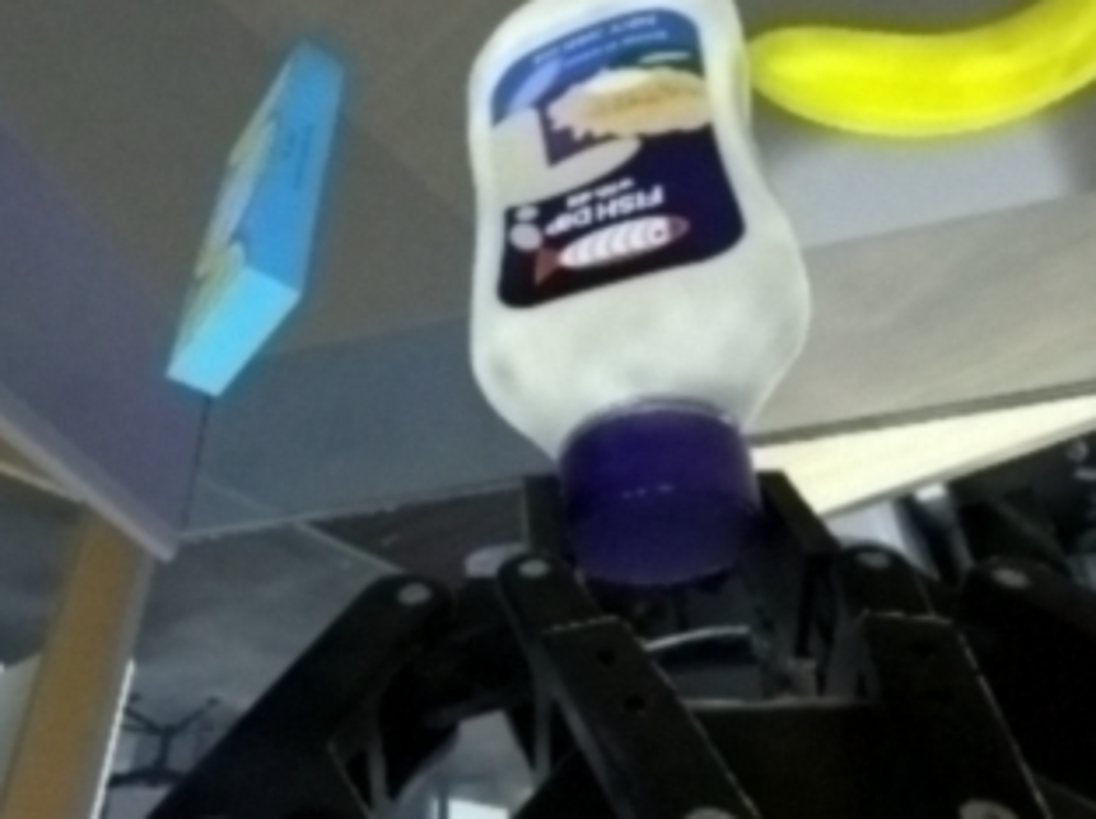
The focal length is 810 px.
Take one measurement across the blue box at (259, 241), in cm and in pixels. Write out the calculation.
Actual size ≈ 14.4 cm
Edges: (212, 394), (319, 52)
Apparent size = √((319 - 212)² + (394 - 52)²) = 358 px
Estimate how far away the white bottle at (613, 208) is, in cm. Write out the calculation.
Actual size ≈ 7.1 cm
Edges: (476, 227), (773, 188)
Apparent size = √((773 - 476)² + (227 - 188)²) = 300 px
Distance = focal length × actual size / apparent size = 810 × 7.1 / 300 = 19.2 cm
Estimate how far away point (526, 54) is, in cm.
22.2
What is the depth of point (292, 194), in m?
0.278
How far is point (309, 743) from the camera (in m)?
0.090
